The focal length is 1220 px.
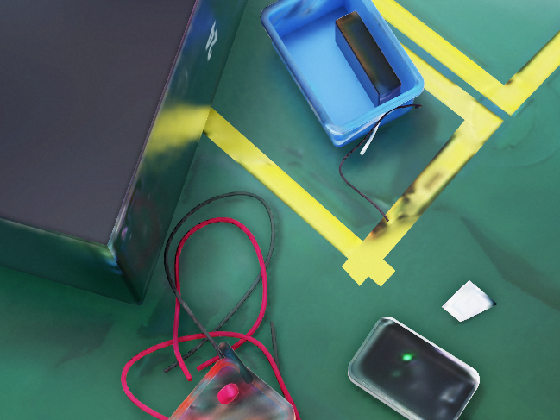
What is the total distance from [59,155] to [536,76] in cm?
47.2

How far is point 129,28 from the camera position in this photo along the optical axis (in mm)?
1001

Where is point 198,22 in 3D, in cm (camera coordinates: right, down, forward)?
(-7.0, -16.0, 103.0)

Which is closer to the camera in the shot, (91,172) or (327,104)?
(91,172)

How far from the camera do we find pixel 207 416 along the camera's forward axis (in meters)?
1.016

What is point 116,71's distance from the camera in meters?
0.988

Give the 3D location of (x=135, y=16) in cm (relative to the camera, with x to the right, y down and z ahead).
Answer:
(-12.0, -16.1, 100.5)

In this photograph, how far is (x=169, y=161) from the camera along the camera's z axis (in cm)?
106.0

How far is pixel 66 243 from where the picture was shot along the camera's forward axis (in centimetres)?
96.5

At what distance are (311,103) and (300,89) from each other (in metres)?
0.061

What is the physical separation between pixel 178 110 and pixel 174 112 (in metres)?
0.011

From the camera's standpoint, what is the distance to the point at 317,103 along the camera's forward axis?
1.107 metres

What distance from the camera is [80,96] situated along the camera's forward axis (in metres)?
0.982

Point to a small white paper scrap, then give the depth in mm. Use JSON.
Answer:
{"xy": [476, 298], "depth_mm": 1083}

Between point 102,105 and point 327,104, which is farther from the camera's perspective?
point 327,104

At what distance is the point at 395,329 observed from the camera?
3.510 feet

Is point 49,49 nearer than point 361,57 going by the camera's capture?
Yes

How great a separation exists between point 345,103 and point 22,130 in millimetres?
333
